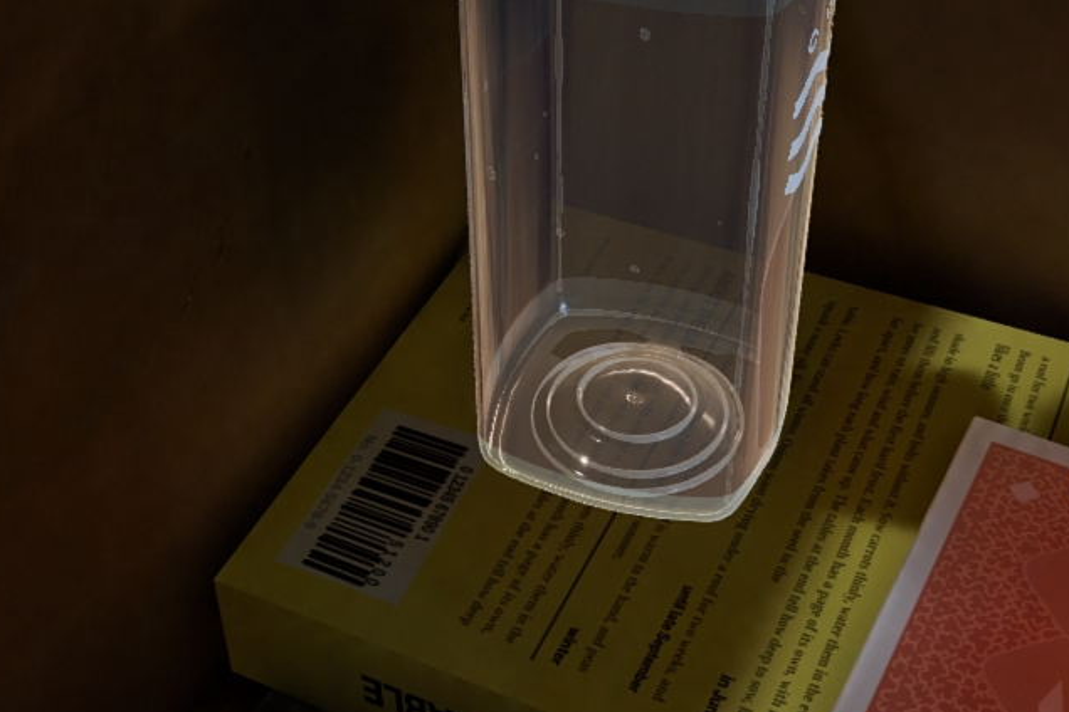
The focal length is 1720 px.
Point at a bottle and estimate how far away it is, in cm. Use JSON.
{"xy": [686, 59], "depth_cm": 27.6}
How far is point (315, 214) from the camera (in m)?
0.362
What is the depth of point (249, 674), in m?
0.358
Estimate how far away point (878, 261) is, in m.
0.415
